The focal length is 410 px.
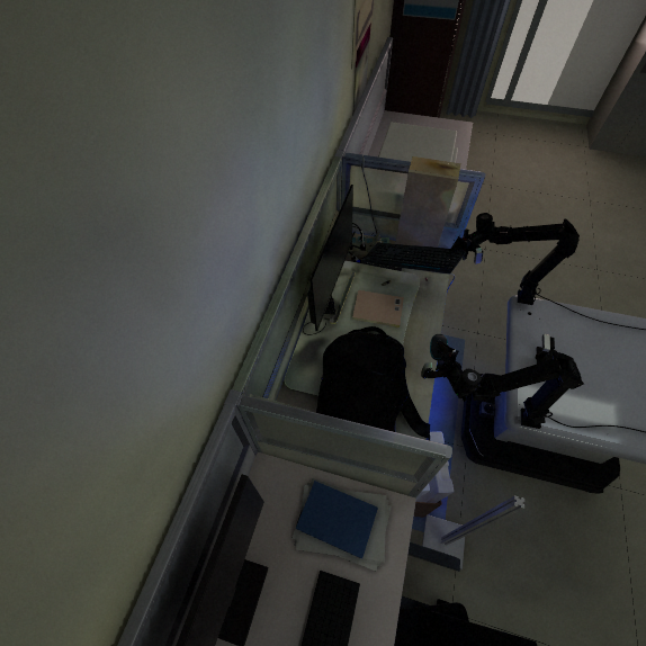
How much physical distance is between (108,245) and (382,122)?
8.729 feet

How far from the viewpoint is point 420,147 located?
7.127ft

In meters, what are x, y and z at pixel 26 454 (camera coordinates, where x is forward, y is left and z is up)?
(0.549, 0.404, -0.178)

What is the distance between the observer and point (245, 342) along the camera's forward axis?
4.317ft

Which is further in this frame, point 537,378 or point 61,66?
point 537,378

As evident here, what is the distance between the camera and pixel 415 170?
5.642 ft

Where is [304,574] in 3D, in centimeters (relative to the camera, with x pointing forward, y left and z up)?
(133.4, 6.2, -82.7)

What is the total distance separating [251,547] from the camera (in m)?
1.379

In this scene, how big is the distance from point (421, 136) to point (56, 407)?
2.191 m

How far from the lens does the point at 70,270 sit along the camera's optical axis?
0.556 meters

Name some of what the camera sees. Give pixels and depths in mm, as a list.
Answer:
- tall beige box (436, 193): 1760 mm
- black monitor (323, 268): 1560 mm
- black keyboard (437, 256): 1772 mm
- book (368, 311): 1842 mm

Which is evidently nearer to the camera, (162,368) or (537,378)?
(162,368)

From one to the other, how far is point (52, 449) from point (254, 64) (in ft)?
2.937

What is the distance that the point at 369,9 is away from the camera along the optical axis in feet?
6.466

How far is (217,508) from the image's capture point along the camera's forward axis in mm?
1285

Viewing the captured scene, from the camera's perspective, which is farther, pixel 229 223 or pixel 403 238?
pixel 403 238

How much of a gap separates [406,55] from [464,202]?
5.064 ft

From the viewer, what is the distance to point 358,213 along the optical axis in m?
2.116
